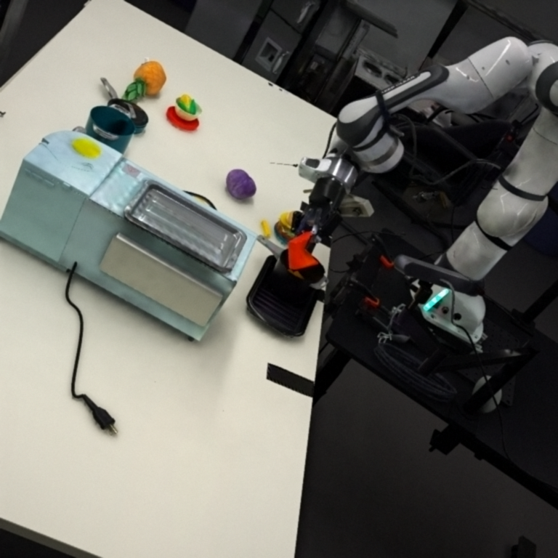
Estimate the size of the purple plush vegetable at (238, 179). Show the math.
Physical span ≈ 7.9 cm
Edge pixels: (235, 169), (245, 198)
Apparent span = √((245 - 235)² + (198 - 169)²) = 31 px
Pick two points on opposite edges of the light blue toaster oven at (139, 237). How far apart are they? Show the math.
Physical span ≈ 44.8 cm
Edge pixels: (18, 170), (233, 289)
Apparent span = √((233 - 18)² + (289 - 170)²) = 246 px
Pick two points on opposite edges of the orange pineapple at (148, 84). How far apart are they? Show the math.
Physical span ≈ 7.8 cm
Edge pixels: (133, 77), (159, 90)
Apparent span = √((159 - 133)² + (90 - 77)²) = 29 px
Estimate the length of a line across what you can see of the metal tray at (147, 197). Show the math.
Physical span ≈ 23.0 cm
Edge pixels: (134, 195), (239, 254)
Apparent span = √((239 - 134)² + (254 - 195)²) = 120 px
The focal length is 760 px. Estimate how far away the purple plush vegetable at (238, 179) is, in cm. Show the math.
Depth = focal length · physical span / apparent span = 760 · 7.9 / 31 = 193.7 cm
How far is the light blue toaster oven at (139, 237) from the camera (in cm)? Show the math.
Depth = focal length · physical span / apparent span = 760 · 44.8 / 246 = 138.4 cm
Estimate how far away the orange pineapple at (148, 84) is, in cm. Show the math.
Depth = focal length · physical span / apparent span = 760 · 7.8 / 29 = 204.4 cm
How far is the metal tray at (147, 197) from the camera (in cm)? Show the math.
Depth = focal length · physical span / apparent span = 760 · 23.0 / 120 = 145.7 cm
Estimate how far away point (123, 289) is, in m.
1.495
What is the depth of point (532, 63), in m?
1.580
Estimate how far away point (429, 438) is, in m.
2.951
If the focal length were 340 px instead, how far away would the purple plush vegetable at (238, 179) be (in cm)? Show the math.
Depth = focal length · physical span / apparent span = 340 · 7.9 / 31 = 86.6 cm
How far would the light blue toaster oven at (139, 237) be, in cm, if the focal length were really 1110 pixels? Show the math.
Depth = focal length · physical span / apparent span = 1110 · 44.8 / 246 = 202.1 cm
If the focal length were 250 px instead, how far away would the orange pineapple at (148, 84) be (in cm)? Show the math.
Depth = focal length · physical span / apparent span = 250 · 7.8 / 29 = 67.2 cm
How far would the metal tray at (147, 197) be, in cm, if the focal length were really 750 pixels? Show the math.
Depth = focal length · physical span / apparent span = 750 · 23.0 / 120 = 143.8 cm
